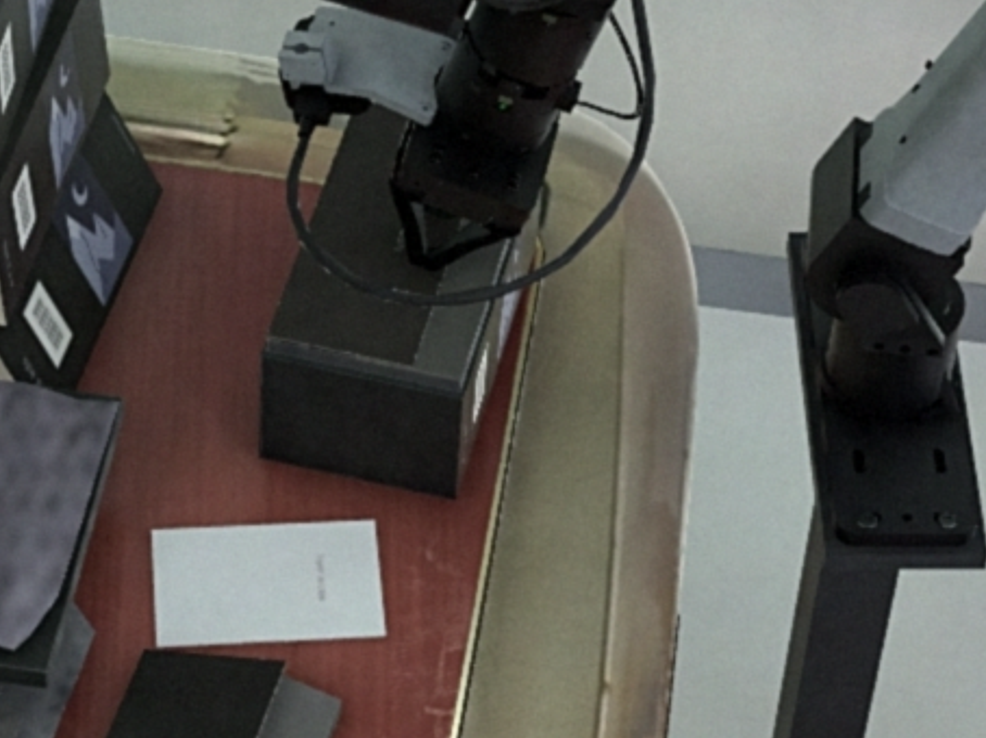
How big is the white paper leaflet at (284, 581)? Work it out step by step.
Real size ~ 10.8 cm
Edges: (154, 588), (379, 577)
Size in pixels = sqrt((379 - 154)**2 + (588 - 577)**2) = 225 px
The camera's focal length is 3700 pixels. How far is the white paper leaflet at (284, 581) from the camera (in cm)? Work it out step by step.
Distance from the camera = focal length * real size / size in pixels = 3700 * 10.8 / 225 = 177.6 cm
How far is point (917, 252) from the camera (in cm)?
173.5
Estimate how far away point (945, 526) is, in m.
1.787
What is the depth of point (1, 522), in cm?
169.9
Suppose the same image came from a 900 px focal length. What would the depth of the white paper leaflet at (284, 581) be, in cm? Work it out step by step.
Distance from the camera = focal length * real size / size in pixels = 900 * 10.8 / 225 = 43.2 cm
